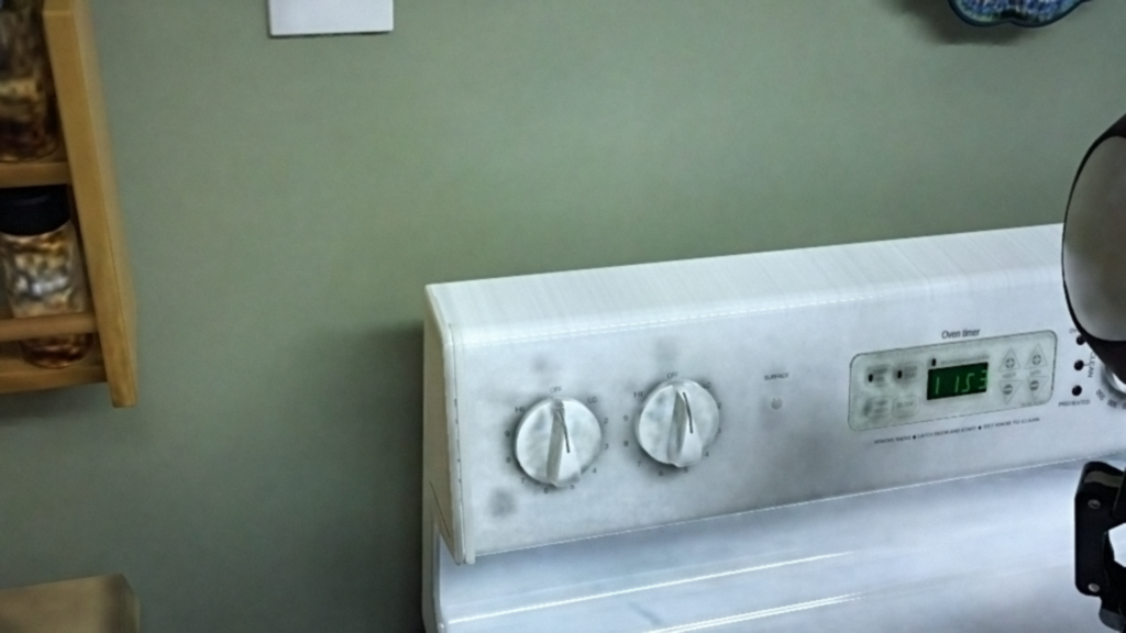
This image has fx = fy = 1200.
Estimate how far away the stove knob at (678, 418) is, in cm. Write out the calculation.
Actual span ≈ 5.0 cm
Edges: (653, 457), (700, 386)
Apparent span = √((700 − 653)² + (457 − 386)²) = 85 px
Depth = focal length × actual span / apparent span = 1200 × 5.0 / 85 = 70.6 cm
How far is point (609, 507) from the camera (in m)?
0.719
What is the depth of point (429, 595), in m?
0.815
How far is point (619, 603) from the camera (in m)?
0.826
